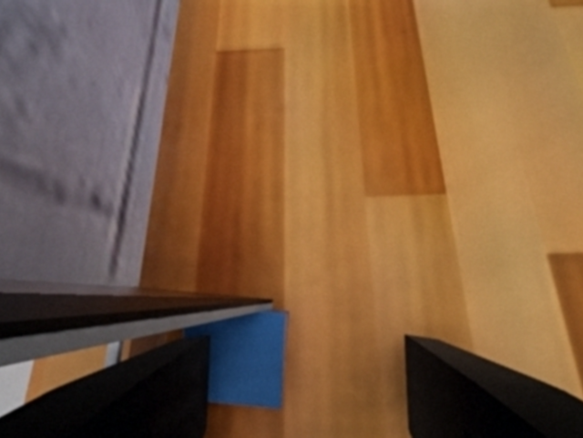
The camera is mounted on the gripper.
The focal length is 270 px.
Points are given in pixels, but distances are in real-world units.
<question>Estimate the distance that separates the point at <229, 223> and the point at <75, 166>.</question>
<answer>4.6 cm</answer>
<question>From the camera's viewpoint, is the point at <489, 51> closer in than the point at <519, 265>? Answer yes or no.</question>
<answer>no</answer>
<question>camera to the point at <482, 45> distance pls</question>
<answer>11.2 cm</answer>
